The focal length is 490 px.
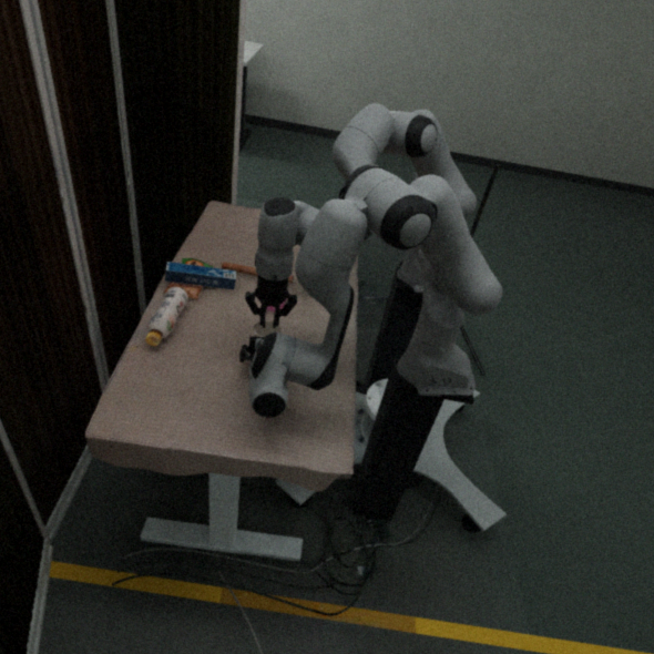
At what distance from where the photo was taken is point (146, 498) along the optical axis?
1.709 metres

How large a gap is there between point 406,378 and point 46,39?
1222 mm

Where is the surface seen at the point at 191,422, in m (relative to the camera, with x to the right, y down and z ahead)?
(-0.318, 0.225, 1.159)

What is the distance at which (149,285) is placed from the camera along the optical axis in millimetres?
2216

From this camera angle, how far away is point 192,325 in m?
1.426

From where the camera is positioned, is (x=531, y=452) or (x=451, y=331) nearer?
(x=451, y=331)

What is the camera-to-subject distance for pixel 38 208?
1.251 metres

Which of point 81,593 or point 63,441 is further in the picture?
point 63,441

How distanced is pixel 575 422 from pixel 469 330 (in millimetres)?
722

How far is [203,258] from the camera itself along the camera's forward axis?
66.91 inches

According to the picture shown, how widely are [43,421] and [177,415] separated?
526mm

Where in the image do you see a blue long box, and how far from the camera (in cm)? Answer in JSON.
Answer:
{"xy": [192, 277], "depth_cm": 153.3}

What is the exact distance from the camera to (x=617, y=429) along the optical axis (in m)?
2.310

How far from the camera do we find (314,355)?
1071 mm

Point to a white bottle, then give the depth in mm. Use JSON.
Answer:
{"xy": [167, 322], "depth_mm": 1340}

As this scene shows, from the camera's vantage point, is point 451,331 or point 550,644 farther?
point 550,644

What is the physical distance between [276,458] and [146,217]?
1.327 metres

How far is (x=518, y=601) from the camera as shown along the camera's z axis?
63.54 inches

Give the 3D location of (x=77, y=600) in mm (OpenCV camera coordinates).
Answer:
(-726, 795, 1436)
